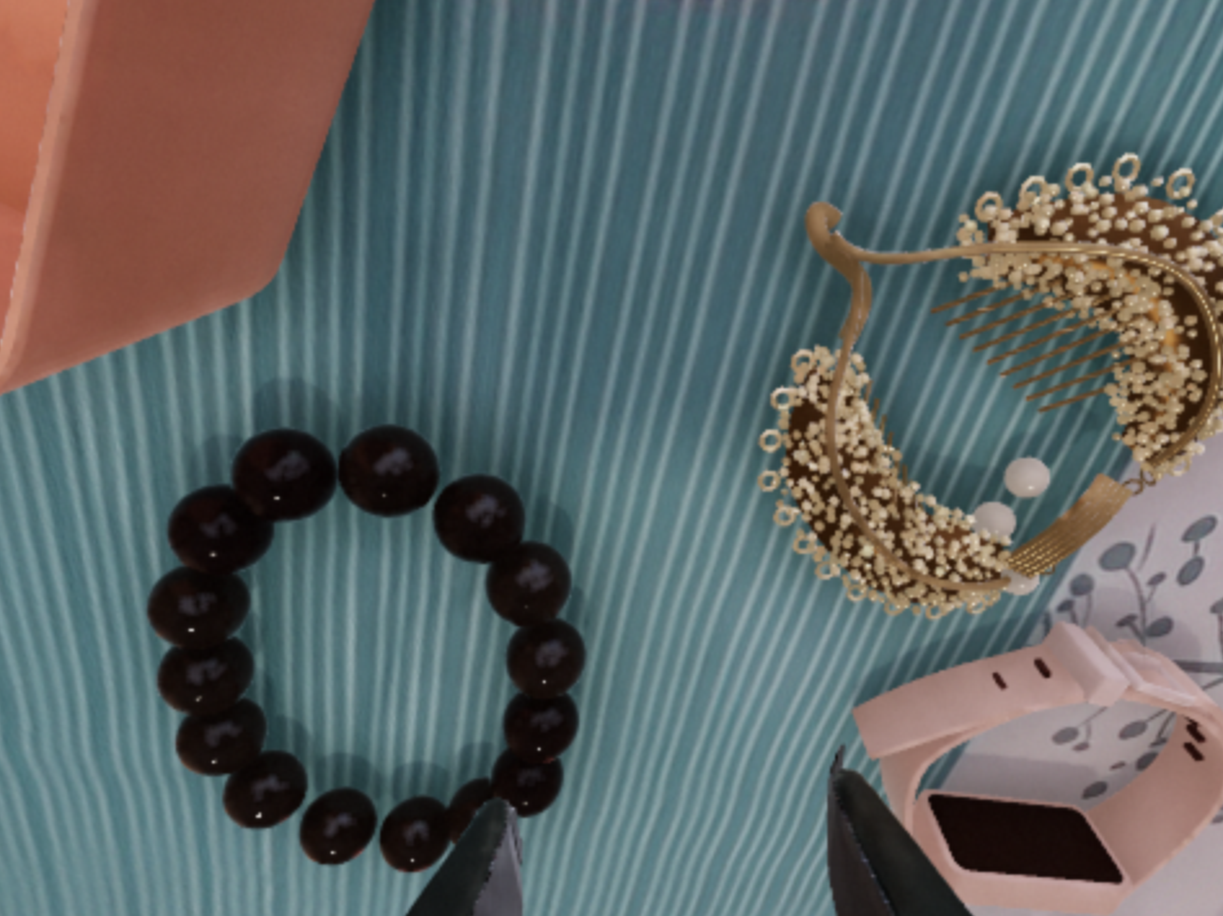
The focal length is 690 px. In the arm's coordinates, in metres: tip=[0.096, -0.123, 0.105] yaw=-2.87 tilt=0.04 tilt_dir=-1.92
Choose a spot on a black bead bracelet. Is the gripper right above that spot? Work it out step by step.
Black bead bracelet: at (259, 798)
Going straight down, the gripper lands at: (664, 616)
Gap right in the image ≈ -0.083 m
Gap up in the image ≈ -0.028 m
Image right, in the arm's axes = (cos(yaw), sin(yaw)) = (cos(-2.87), sin(-2.87)) = (-0.963, -0.268)
Image up, in the arm's axes = (-sin(yaw), cos(yaw)) = (0.268, -0.963)
Move = gap right · image right + gap up · image up = -0.083 · (-0.963, -0.268) + (-0.028) · (0.268, -0.963) = (0.072, 0.049) m
Target = tip + move = (0.096, -0.123) + (0.072, 0.049) = (0.168, -0.074) m
Distance to move = √(0.072² + 0.049²) = 0.087 m
Lined up (within 0.02 m)? 0.087 ≥ 0.02, so no
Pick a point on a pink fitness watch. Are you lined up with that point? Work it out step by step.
Pink fitness watch: at (970, 844)
Going straight down, the gripper lands at: (664, 616)
Gap right in the image ≈ 0.063 m
Gap up in the image ≈ -0.056 m
Image right, in the arm's axes = (cos(yaw), sin(yaw)) = (cos(-2.87), sin(-2.87)) = (-0.963, -0.268)
Image up, in the arm's axes = (-sin(yaw), cos(yaw)) = (0.268, -0.963)
Move = gap right · image right + gap up · image up = 0.063 · (-0.963, -0.268) + (-0.056) · (0.268, -0.963) = (-0.076, 0.037) m
Target = tip + move = (0.096, -0.123) + (-0.076, 0.037) = (0.020, -0.086) m
Distance to move = √((-0.076)² + 0.037²) = 0.085 m
Lined up (within 0.02 m)? 0.085 ≥ 0.02, so no
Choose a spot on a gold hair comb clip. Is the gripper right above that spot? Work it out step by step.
Gold hair comb clip: at (1092, 236)
Going straight down, the gripper lands at: (664, 616)
Gap right in the image ≈ 0.064 m
Gap up in the image ≈ 0.069 m
Image right, in the arm's axes = (cos(yaw), sin(yaw)) = (cos(-2.87), sin(-2.87)) = (-0.963, -0.268)
Image up, in the arm's axes = (-sin(yaw), cos(yaw)) = (0.268, -0.963)
Move = gap right · image right + gap up · image up = 0.064 · (-0.963, -0.268) + 0.069 · (0.268, -0.963) = (-0.043, -0.084) m
Target = tip + move = (0.096, -0.123) + (-0.043, -0.084) = (0.053, -0.207) m
Distance to move = √((-0.043)² + (-0.084)²) = 0.094 m
Lined up (within 0.02 m)? 0.094 ≥ 0.02, so no
